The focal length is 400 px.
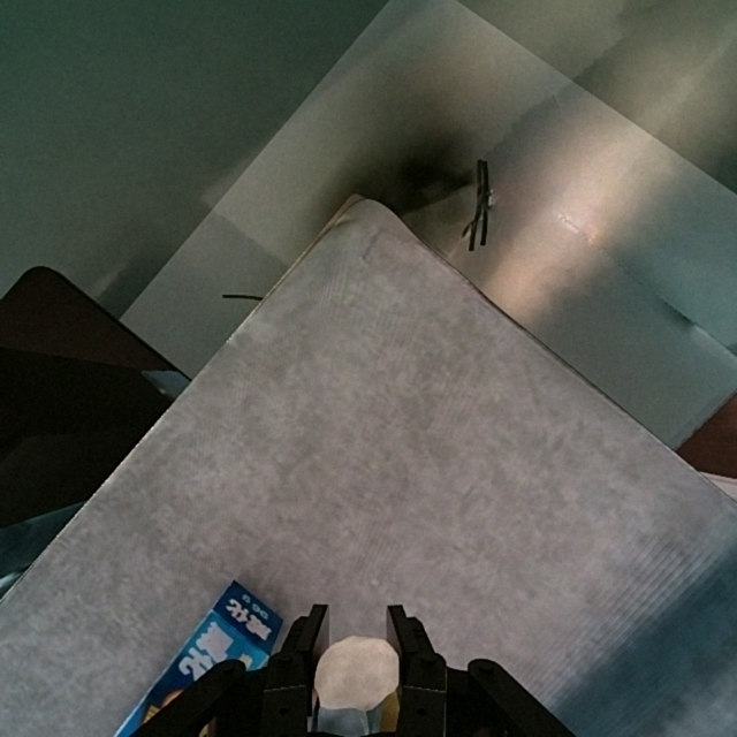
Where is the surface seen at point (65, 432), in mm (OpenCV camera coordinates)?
(-307, 65, 407)

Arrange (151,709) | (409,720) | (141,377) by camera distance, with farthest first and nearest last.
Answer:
(141,377)
(151,709)
(409,720)

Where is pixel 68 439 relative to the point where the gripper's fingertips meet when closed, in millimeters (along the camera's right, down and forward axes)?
(-306, -42, 243)

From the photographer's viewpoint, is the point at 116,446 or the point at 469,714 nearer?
the point at 469,714

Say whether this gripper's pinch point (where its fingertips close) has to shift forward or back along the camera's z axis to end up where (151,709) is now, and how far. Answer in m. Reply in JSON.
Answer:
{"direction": "forward", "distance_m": 0.118}

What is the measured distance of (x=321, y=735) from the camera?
0.359 feet

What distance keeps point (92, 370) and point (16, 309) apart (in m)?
0.58

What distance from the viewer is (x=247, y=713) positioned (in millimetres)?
128

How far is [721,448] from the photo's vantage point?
2.840 feet

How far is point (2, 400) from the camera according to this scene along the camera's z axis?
1.156ft

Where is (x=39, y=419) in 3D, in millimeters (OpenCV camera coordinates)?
(-321, 50, 394)

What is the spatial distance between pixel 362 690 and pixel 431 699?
4.1 cm

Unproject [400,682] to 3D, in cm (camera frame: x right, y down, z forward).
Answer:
(1.2, 11.4, 14.7)

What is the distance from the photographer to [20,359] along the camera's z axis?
455 mm

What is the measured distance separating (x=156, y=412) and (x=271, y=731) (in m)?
0.59

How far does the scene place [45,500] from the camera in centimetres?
47.1

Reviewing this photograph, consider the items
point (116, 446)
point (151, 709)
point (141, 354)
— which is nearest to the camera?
point (151, 709)

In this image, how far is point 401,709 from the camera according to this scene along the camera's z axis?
109 millimetres

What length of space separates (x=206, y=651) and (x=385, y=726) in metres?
0.20

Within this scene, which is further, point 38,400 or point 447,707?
point 38,400

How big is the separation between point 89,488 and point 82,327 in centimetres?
54.3

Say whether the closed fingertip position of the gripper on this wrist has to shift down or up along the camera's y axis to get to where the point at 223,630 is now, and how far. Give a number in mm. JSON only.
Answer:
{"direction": "down", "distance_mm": 78}

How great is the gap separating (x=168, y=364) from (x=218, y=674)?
899 millimetres

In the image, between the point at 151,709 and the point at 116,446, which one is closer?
the point at 151,709

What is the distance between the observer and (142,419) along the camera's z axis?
0.56 meters

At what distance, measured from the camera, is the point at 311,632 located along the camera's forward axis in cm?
15.6

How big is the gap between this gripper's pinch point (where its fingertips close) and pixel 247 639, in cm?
17.1
